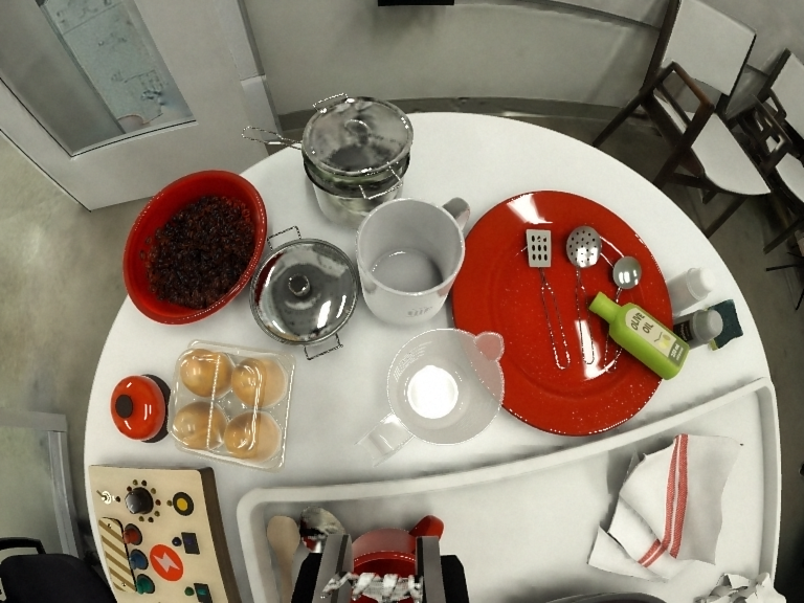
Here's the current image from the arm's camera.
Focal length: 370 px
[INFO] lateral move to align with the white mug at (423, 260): right: 0.027 m
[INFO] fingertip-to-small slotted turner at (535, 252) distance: 0.328 m
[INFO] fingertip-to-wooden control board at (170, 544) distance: 0.295 m
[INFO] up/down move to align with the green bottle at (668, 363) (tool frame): down: 0.020 m
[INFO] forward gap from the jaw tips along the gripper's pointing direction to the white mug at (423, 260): 0.280 m
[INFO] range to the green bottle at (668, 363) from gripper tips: 0.328 m
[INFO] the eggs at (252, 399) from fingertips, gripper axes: left: 0.105 m, then down: 0.023 m, then forward: 0.150 m
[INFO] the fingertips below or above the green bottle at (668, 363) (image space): below
